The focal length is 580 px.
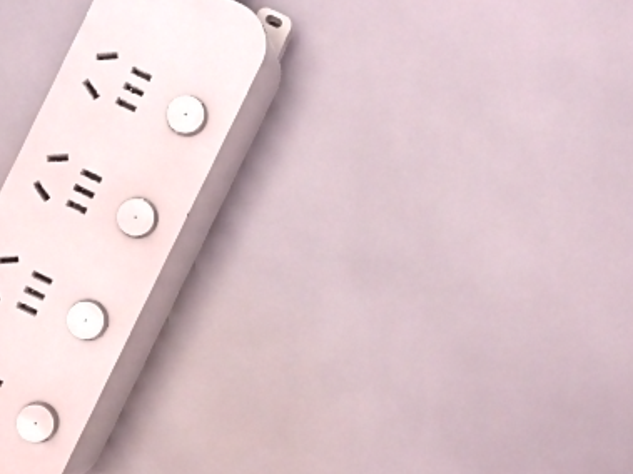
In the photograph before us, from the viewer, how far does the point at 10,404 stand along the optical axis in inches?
8.44

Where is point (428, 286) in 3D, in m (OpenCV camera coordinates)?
(0.047, 0.021, 0.239)

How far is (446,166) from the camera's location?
0.243 meters

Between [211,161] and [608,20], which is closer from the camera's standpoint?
[211,161]

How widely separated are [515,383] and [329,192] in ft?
0.365

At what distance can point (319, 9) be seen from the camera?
0.252 meters

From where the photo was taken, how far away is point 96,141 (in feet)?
0.727

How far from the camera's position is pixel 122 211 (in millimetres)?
216

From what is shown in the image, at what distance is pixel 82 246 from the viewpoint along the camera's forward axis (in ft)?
0.716

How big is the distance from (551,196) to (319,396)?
12.9 cm

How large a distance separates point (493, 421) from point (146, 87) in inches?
7.48

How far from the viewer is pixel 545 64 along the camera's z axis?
0.245 metres

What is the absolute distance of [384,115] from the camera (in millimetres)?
247

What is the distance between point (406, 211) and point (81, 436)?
0.505 feet

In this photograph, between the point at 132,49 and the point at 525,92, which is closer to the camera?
the point at 132,49

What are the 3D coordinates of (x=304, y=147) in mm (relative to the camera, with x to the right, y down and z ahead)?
(-4, -37, 248)

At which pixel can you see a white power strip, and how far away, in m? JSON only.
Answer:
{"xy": [30, 388], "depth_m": 0.214}
